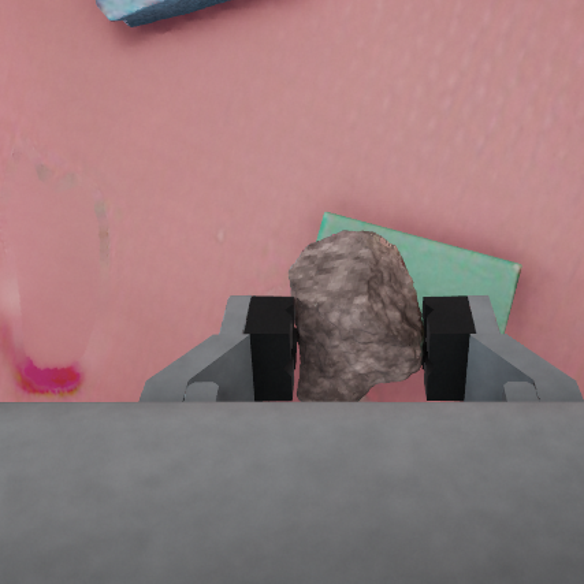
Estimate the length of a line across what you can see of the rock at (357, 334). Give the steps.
Real span ≈ 3.8 cm
Edges: (351, 231), (362, 396)
Span in the image = √((362 − 351)² + (396 − 231)²) = 165 px
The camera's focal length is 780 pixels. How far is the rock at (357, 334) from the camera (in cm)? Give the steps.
Distance from the camera = focal length × real span ÷ span in the image = 780 × 3.8 ÷ 165 = 18.0 cm
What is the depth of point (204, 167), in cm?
25.8
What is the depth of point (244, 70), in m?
0.260
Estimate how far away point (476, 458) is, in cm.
11.6
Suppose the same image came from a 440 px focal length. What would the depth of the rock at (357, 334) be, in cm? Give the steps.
Distance from the camera = focal length × real span ÷ span in the image = 440 × 3.8 ÷ 165 = 10.1 cm
